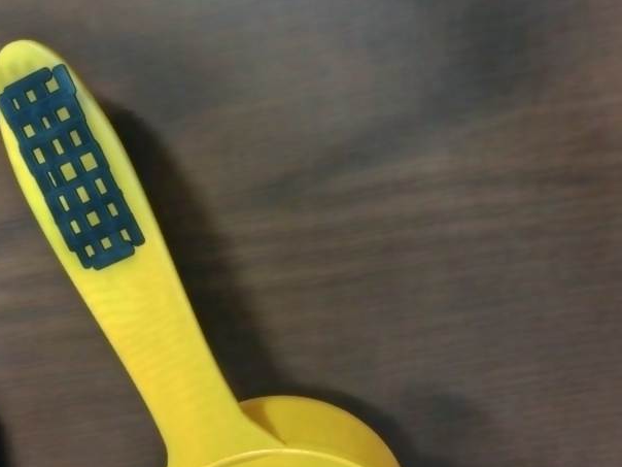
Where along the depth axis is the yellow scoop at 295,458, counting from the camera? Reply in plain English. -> The distance between the lens and the yellow scoop at 295,458 is 0.165m.
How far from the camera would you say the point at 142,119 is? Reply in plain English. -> The distance from the camera to the point at 142,119 is 0.151m.
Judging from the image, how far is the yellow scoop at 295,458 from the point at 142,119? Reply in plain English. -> The segment joining the yellow scoop at 295,458 and the point at 142,119 has a length of 0.095m.
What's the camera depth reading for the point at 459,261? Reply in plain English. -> The point at 459,261 appears at a camera distance of 0.174m.
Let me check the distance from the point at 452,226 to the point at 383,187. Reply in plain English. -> Measured in 3D, the distance from the point at 452,226 to the point at 383,187 is 0.022m.
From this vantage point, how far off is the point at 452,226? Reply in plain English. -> The camera sees the point at 452,226 at a depth of 0.170m.
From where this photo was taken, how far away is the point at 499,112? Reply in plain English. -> In camera coordinates, the point at 499,112 has a depth of 0.158m.
